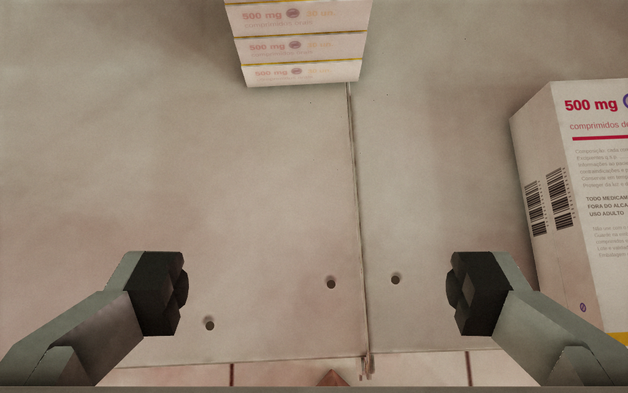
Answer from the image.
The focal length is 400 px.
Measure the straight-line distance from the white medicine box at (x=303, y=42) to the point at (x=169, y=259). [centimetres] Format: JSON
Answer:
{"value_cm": 14.6}
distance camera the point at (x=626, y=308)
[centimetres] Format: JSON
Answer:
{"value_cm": 17.1}
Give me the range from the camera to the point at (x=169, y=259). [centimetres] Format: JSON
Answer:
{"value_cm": 10.8}
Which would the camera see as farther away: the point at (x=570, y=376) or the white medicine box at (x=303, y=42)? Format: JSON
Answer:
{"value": "white medicine box at (x=303, y=42)"}
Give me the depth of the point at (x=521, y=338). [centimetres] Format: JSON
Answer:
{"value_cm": 9.9}
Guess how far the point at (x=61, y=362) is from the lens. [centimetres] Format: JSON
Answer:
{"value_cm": 8.0}
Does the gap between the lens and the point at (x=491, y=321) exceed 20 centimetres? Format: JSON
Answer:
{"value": false}
